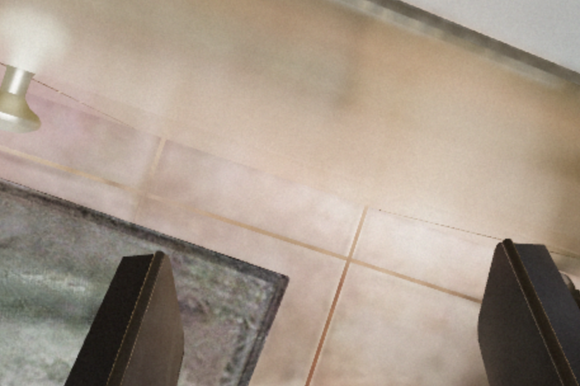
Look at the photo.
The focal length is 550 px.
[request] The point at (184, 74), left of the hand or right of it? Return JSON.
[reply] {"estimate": "left"}
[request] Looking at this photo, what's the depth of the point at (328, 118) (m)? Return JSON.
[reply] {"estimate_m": 0.107}
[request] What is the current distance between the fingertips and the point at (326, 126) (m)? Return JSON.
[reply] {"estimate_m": 0.040}
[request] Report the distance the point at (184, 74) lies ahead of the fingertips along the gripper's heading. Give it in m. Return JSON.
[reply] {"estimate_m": 0.037}
